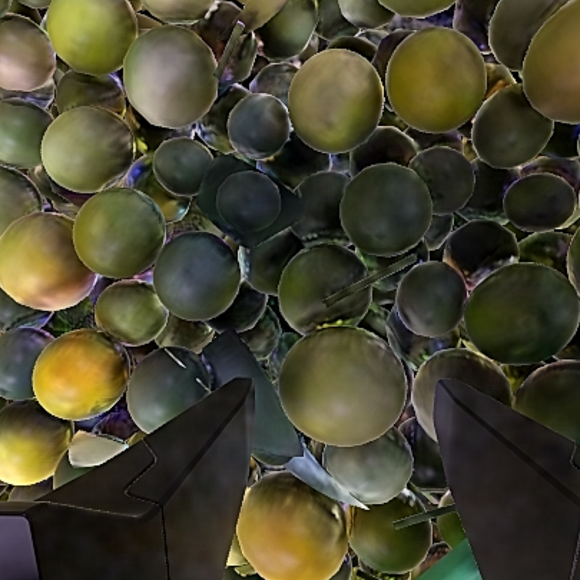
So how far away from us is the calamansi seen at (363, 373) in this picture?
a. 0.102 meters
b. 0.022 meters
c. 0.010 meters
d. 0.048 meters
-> a.
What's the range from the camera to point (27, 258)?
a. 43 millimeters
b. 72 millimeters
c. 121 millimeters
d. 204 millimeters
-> c.
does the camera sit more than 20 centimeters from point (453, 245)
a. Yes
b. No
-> b.
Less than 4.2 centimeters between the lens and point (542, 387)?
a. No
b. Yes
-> a.
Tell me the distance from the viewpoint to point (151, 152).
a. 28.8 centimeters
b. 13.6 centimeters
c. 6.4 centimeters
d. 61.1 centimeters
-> b.
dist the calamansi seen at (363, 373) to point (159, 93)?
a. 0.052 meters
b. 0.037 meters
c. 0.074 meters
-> c.
